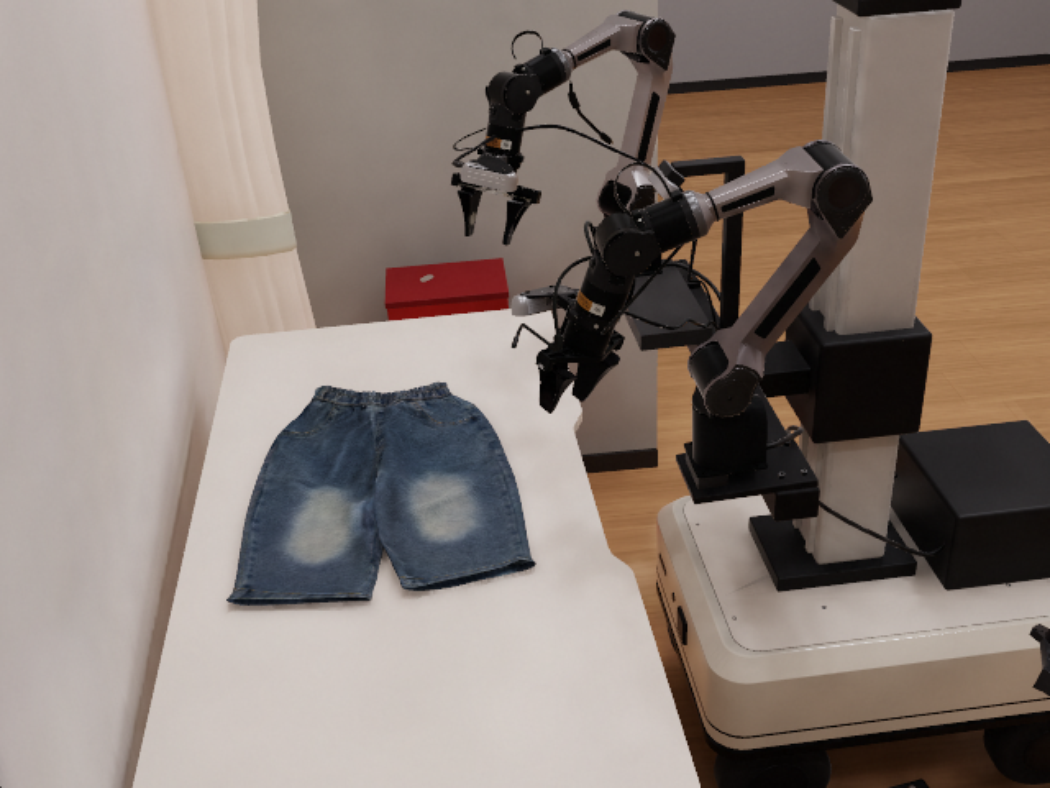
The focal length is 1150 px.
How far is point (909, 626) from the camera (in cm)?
186.6
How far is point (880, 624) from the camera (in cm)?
187.3
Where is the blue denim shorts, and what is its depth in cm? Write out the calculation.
Position in the image: (448, 468)
Edge pixels: (251, 497), (516, 485)
Span in pixels = sqrt((516 - 251)^2 + (497 - 485)^2) = 265 px
Actual span: about 39.0 cm
Depth = focal length * actual span / span in pixels = 1150 * 39.0 / 265 = 169.2 cm
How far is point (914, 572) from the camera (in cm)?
196.7
